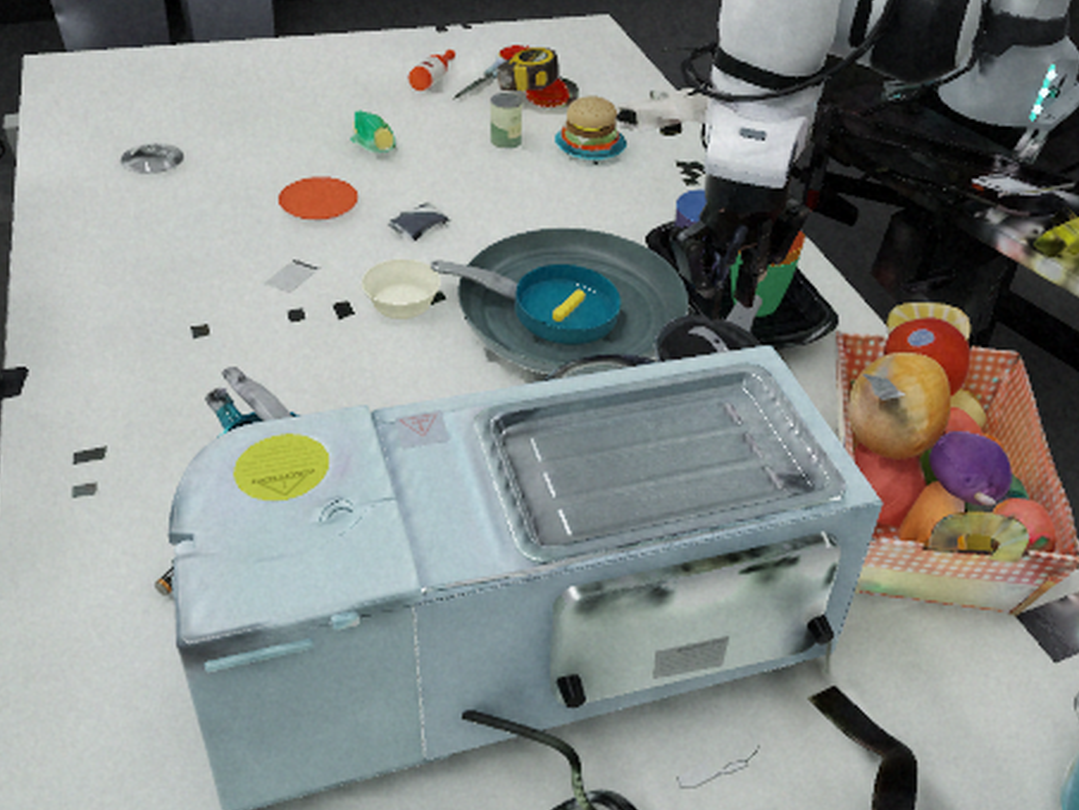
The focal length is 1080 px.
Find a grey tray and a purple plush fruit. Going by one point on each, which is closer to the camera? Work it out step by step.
Grey tray: pixel (637, 482), depth: about 73.8 cm
Purple plush fruit: pixel (965, 477), depth: about 88.4 cm
Compare the depths: 73.8 < 88.4
Answer: grey tray
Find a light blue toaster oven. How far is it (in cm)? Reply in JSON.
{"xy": [375, 661], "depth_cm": 65.7}
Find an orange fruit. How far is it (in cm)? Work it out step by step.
Pixel: (899, 384)
Edge pixels: (899, 353), (899, 459)
Apparent size = 459 - 353 = 106 px
True size: about 8.9 cm
Distance = focal length * true size / apparent size = 1080 * 8.9 / 106 = 90.7 cm
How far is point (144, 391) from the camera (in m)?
1.043
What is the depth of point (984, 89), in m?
1.403
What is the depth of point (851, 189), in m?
1.464
